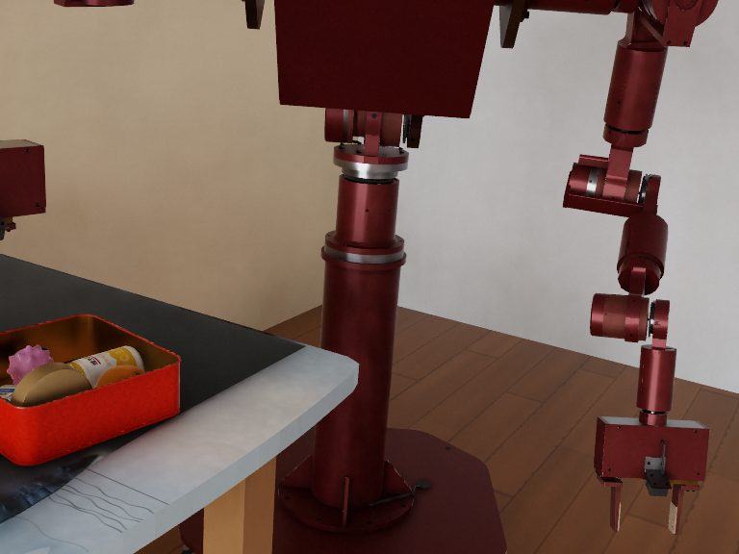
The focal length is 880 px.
Looking at point (12, 281) and point (570, 453), what sits nearer the lens is point (12, 281).
Point (195, 542) has a depth from the camera of 1.46 m.
From the lens, point (69, 36) is about 2.10 m away.
The estimated depth of point (128, 177) from the camera is 2.36 m.
The z-distance from the camera to point (415, 82) is 1.26 m.
The distance of point (635, 436) from point (69, 36) is about 1.61 m.
The range from the camera to point (635, 436) is 1.20 m.
Between point (12, 281) and point (195, 542), the distance is 0.53 m.
